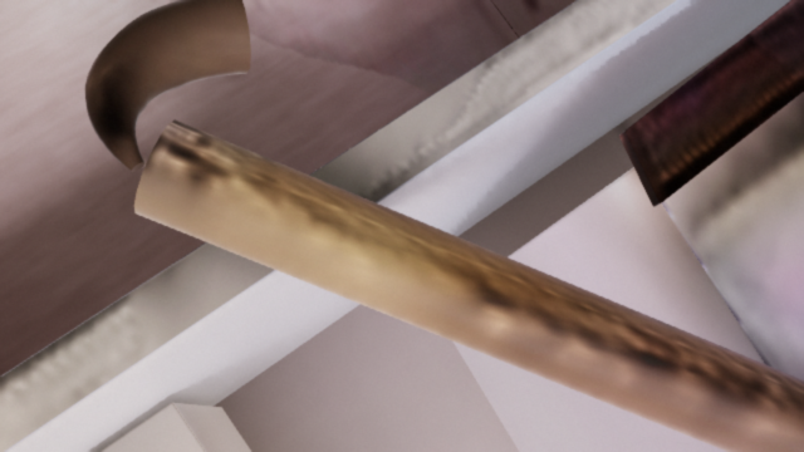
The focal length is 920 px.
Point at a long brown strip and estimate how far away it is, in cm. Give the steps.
Pixel: (611, 335)
Endpoints: (460, 343), (496, 253)
Apparent size = √((496 - 460)² + (343 - 253)²) = 97 px
Actual size ≈ 2.7 cm
Depth = focal length · actual size / apparent size = 920 · 2.7 / 97 = 25.6 cm
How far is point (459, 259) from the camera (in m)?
0.24
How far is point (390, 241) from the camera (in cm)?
24.3
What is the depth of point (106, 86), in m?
0.24
